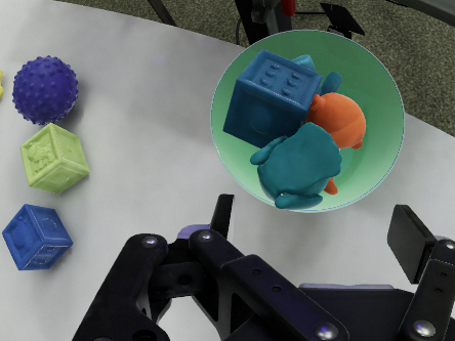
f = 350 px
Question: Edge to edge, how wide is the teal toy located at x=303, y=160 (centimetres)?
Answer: 5.7cm.

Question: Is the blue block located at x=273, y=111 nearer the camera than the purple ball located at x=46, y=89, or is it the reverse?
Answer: The blue block.

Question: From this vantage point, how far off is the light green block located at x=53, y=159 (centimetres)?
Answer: 33.1cm.

